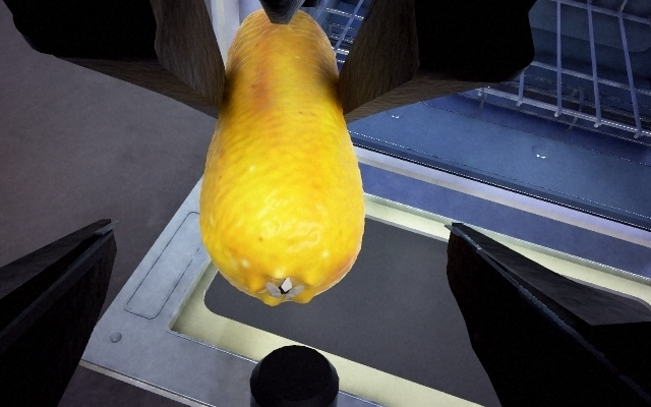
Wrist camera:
I need to know which is nearer the camera, point x=18, y=76 or point x=31, y=202. Between point x=18, y=76 and point x=31, y=202, the one closer to the camera is point x=31, y=202.
Say which is nearer to the lens: point x=148, y=153 or point x=329, y=286. Between point x=329, y=286 and point x=148, y=153, the nearer to the camera turns out to be point x=329, y=286.
From the viewpoint of this shot, is point x=491, y=47 under 180 mm away? Write 1 for yes and 0 for no. 1
What depth would a depth sensor at the camera report for point x=622, y=70? [millimeters] The range from the camera to point x=622, y=70 is 392 mm.
Along the viewing direction, how far away is point x=439, y=118? [millimeters] The range from the camera to point x=439, y=118 is 333 mm.
Using depth, how far is point x=18, y=76 from point x=491, y=47? [millimeters] Straight-line distance, point x=18, y=76 to point x=491, y=47: 386 mm.
What is the direct line distance between point x=622, y=70 and point x=439, y=118? [millimeters] From point x=622, y=70 to point x=439, y=118 it is 180 mm.
So how far is point x=329, y=286 from point x=31, y=202? [millimeters] The distance of point x=329, y=286 from point x=31, y=202 is about 254 mm.
